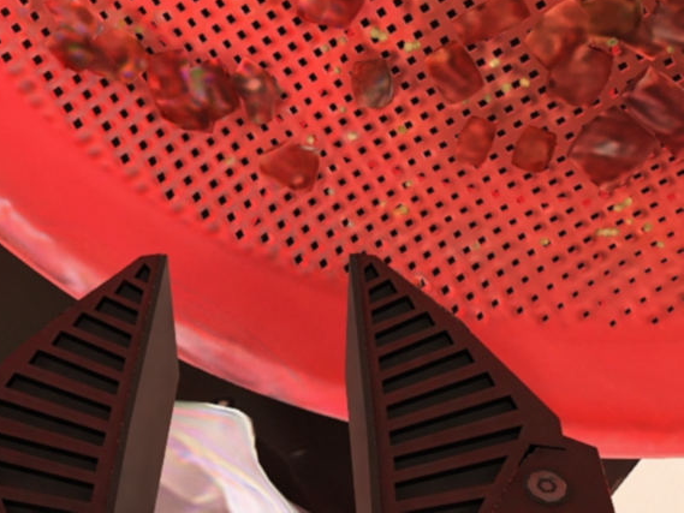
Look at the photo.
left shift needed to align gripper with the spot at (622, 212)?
Nope
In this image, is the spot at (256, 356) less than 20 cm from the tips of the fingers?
Yep
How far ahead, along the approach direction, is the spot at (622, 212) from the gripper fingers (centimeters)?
13.2
